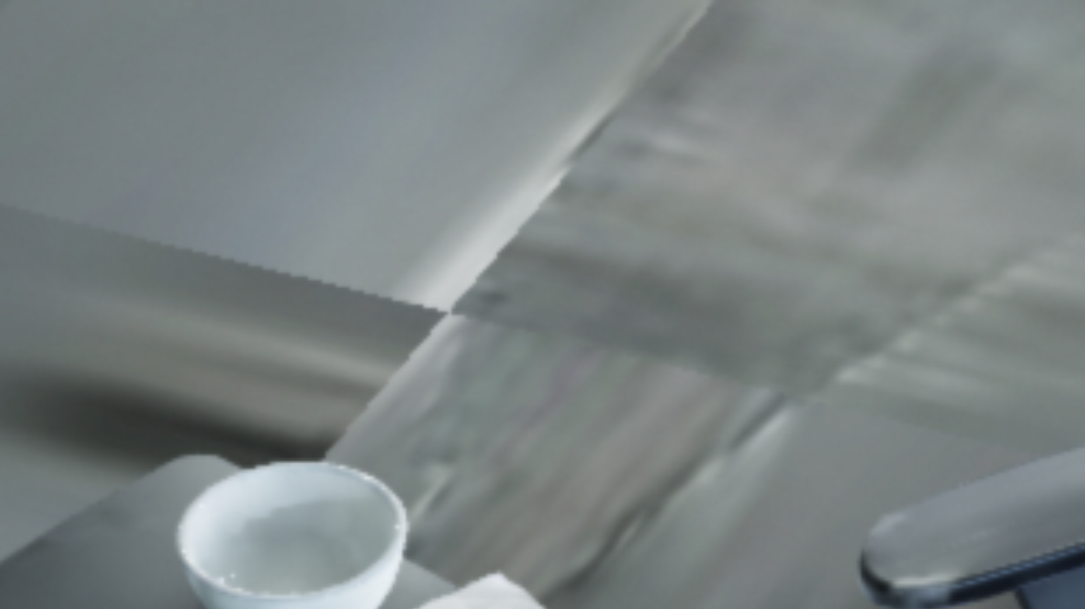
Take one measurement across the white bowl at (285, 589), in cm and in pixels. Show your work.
True span: about 12.7 cm
Edges: (179, 554), (402, 554)
Span in pixels = 402 - 179 = 223 px
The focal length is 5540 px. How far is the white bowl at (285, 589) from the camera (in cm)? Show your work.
Distance = focal length * true span / span in pixels = 5540 * 12.7 / 223 = 315.5 cm
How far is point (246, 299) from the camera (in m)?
4.72
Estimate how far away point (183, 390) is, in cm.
461.9
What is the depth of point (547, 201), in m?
4.80
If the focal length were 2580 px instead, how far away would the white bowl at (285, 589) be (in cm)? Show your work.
Distance = focal length * true span / span in pixels = 2580 * 12.7 / 223 = 146.9 cm
